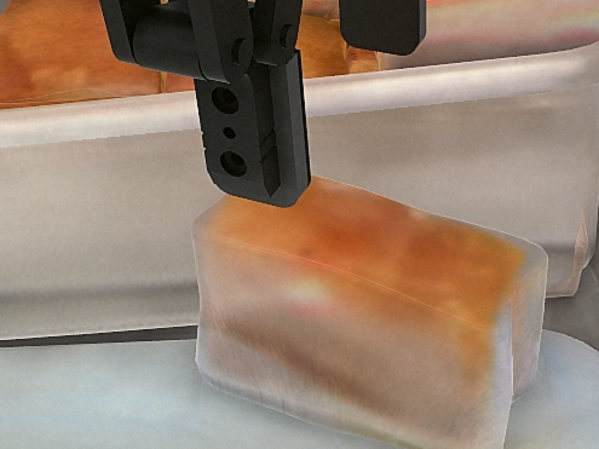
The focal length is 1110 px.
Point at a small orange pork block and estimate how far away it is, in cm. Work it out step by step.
Position in the image: (323, 346)
Edges: (195, 262), (537, 367)
Size in the image = sqrt((537 - 195)^2 + (367 - 262)^2) = 358 px
Actual size: about 10.0 cm
Depth = focal length * actual size / size in the image = 1110 * 10.0 / 358 = 31.0 cm
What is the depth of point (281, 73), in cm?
22.5
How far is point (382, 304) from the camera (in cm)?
28.9
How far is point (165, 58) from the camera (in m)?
0.204
